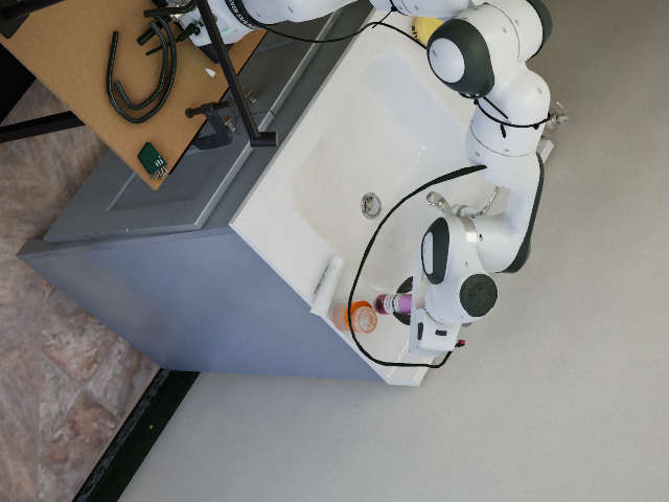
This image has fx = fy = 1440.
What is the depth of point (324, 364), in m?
2.895
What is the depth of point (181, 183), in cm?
284.9
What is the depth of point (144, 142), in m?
2.526
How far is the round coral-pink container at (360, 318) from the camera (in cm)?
261.3
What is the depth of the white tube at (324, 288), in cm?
265.8
